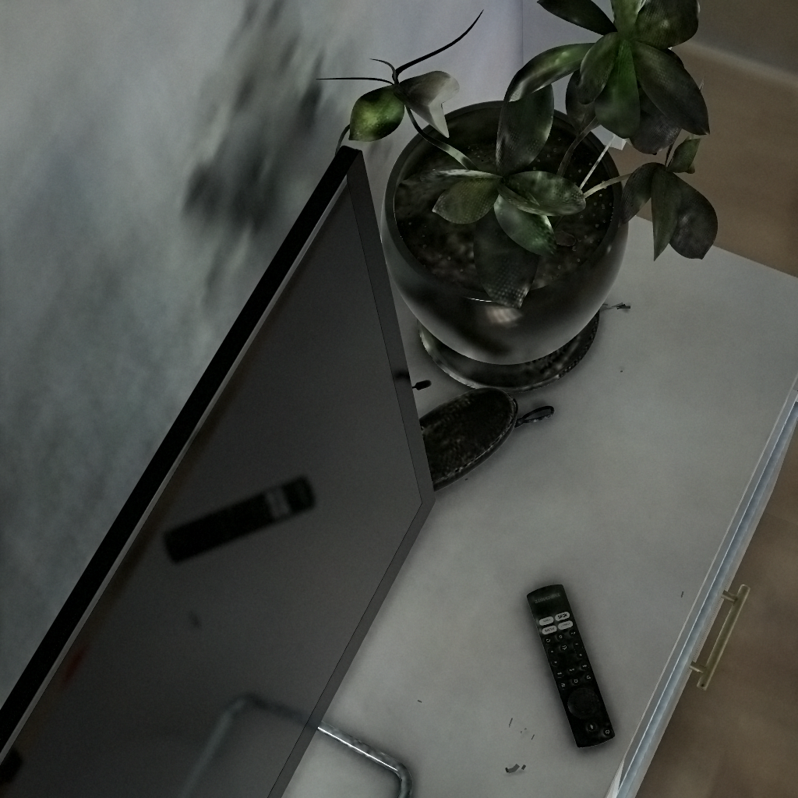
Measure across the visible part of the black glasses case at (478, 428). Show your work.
Physical span ≈ 6.8 cm
Edges: (456, 395), (495, 452)
Span in the image = √((495 − 456)² + (452 − 395)²) = 69 px
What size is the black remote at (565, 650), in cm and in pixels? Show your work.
Physical span ≈ 15.7 cm
Edges: (543, 586), (597, 744)
Span in the image = √((597 − 543)² + (744 − 586)²) = 167 px
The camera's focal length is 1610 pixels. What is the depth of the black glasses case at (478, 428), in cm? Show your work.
Depth = focal length × physical span ÷ span in the image = 1610 × 6.8 ÷ 69 = 158.7 cm
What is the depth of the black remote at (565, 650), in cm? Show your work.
Depth = focal length × physical span ÷ span in the image = 1610 × 15.7 ÷ 167 = 151.4 cm
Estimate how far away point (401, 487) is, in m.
1.433
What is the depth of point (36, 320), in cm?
122.3
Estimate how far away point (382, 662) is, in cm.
153.2
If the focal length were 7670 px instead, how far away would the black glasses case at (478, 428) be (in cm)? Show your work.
Depth = focal length × physical span ÷ span in the image = 7670 × 6.8 ÷ 69 = 755.9 cm
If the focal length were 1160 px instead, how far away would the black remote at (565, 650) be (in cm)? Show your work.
Depth = focal length × physical span ÷ span in the image = 1160 × 15.7 ÷ 167 = 109.1 cm
